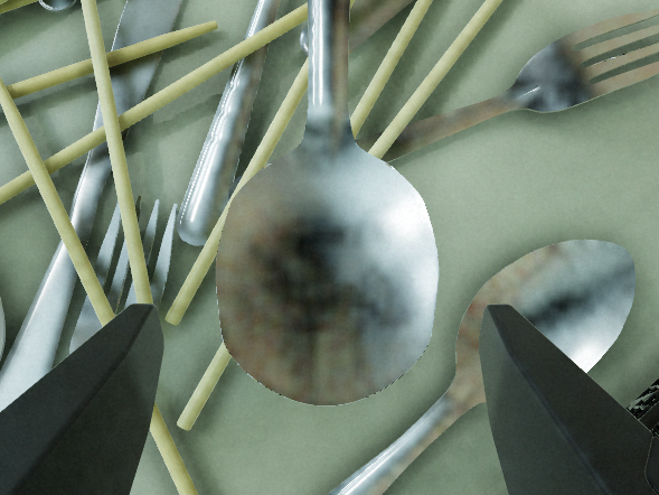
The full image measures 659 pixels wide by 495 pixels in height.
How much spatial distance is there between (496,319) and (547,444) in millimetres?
24

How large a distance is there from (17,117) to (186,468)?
131mm

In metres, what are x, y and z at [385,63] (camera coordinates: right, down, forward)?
(0.020, -0.065, 0.213)

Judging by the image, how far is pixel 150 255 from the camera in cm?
20.9

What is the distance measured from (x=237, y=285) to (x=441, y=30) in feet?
0.500

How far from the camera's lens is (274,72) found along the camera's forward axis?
222 mm

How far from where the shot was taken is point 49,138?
21.9 cm

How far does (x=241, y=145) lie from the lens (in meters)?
0.212

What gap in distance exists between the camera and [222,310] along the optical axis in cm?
11.1

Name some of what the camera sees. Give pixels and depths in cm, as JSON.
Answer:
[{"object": "silver fork", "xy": [545, 87], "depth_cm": 21.0}, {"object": "silver spoon", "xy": [357, 282], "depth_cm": 11.9}, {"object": "bamboo chopstick", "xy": [18, 132], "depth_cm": 20.5}]

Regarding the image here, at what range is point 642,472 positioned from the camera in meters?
0.067

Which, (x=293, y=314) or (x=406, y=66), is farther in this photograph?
(x=406, y=66)

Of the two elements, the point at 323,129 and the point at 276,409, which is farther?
the point at 276,409

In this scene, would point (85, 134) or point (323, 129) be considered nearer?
point (323, 129)

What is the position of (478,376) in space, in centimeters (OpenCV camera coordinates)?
(4.9, 4.2, 19.5)

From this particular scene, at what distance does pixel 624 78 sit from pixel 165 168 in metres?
0.163

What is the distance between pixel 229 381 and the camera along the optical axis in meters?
0.200

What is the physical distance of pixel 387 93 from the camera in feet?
0.720
